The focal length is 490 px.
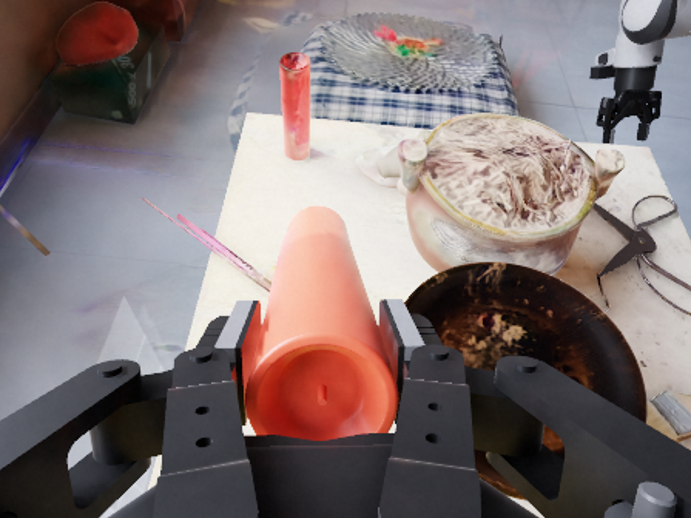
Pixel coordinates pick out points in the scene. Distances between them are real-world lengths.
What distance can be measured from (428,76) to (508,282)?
3.255 ft

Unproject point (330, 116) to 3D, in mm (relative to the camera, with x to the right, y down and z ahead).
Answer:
(-35, -341, 1189)

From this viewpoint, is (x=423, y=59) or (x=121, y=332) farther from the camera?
(x=423, y=59)

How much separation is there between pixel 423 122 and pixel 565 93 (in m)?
0.829

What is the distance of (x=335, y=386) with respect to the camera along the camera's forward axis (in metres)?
0.129

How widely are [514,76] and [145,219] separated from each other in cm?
133.6

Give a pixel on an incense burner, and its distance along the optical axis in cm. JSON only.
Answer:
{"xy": [494, 216], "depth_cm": 45.2}

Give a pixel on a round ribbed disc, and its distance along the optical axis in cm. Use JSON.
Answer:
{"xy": [446, 47], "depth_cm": 141.3}

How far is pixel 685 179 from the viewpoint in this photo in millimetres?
1500

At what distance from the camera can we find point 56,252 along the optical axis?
46.27 inches

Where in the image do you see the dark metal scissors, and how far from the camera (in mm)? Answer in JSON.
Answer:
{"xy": [637, 248], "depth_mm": 620}

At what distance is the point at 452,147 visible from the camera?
1.610 feet

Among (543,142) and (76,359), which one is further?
(76,359)

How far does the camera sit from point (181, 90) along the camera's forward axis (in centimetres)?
158.8

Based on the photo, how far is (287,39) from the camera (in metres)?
1.813

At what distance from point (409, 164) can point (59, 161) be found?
1.247 m

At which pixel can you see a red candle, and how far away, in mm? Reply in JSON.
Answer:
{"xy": [318, 310], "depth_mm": 131}

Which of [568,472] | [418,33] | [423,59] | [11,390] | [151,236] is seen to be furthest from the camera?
[418,33]

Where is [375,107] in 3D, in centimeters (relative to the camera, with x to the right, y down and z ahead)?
(7.2, -36.3, 119.3)

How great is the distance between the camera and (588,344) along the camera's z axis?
1.309ft

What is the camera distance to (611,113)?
3.581 ft
